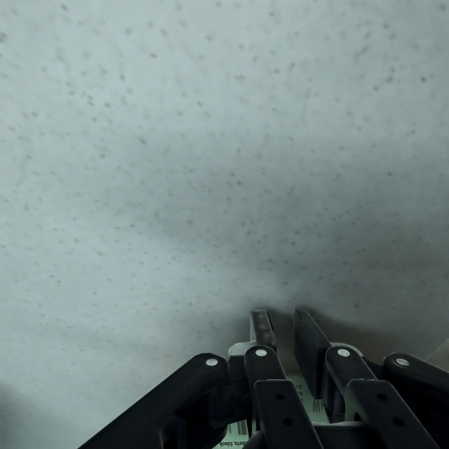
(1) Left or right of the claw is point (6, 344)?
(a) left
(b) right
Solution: a
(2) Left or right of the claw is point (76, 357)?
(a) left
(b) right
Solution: a
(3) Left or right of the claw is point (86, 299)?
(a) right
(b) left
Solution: b
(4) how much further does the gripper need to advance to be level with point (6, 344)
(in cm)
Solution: 1.8 centimetres
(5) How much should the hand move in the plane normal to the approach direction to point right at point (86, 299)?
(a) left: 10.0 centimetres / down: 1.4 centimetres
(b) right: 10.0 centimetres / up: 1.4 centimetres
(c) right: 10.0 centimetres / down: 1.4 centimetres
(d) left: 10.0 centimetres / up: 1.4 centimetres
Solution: d
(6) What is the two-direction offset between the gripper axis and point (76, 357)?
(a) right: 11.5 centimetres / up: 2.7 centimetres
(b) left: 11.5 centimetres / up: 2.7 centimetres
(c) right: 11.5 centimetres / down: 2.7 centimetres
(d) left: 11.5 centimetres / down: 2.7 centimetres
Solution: d
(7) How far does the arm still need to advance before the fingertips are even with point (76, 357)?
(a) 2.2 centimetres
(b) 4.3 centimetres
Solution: a
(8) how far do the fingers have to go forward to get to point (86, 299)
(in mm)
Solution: 7 millimetres
